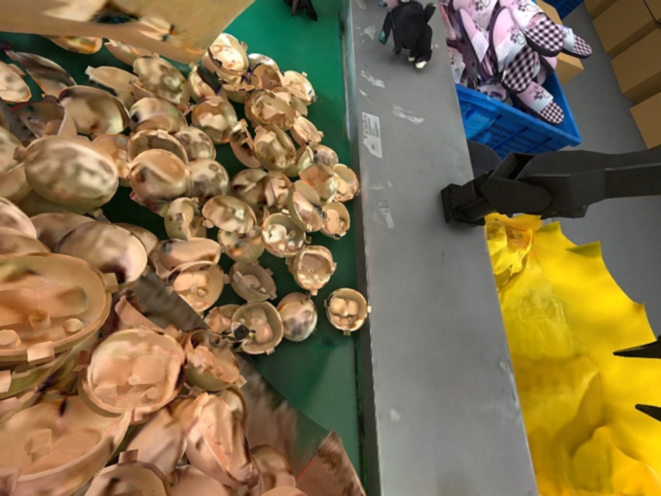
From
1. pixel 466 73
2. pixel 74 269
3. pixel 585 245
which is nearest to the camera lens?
pixel 74 269

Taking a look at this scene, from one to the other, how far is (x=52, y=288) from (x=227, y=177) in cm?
19.5

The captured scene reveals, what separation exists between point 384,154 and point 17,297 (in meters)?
0.411

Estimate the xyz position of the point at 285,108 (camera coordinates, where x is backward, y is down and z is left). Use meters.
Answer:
(-0.357, -0.186, 0.061)

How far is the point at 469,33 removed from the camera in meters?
0.912

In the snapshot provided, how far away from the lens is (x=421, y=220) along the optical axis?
41.0 cm

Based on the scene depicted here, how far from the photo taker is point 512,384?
0.387 m

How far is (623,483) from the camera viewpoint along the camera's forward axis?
58.5cm

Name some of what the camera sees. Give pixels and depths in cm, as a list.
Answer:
- domed plastic shell [260, 282]: 31.4 cm

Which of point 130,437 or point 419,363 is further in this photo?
point 419,363

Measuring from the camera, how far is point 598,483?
630 mm

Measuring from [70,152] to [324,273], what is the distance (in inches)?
9.77

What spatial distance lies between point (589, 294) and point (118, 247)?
105.8 cm

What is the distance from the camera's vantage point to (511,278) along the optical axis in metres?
0.793

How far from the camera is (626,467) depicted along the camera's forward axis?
0.601 m

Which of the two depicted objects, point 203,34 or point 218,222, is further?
point 203,34

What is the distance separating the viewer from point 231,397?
0.721 feet

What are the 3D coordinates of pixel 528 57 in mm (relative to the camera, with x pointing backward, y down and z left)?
(-985, -705, -730)
